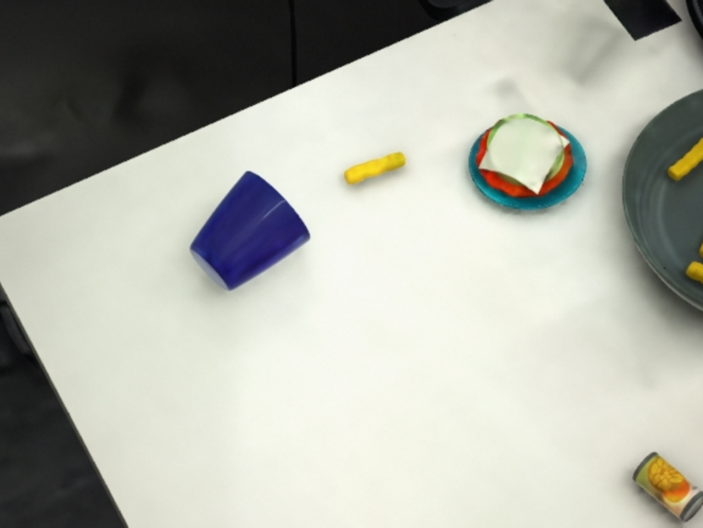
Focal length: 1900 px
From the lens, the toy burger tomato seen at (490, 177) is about 163 cm away.
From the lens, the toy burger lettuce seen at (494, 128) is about 163 cm away.
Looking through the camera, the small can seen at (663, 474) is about 145 cm away.
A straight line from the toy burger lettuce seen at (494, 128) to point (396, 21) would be 111 cm long.
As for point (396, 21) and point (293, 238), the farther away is point (396, 21).
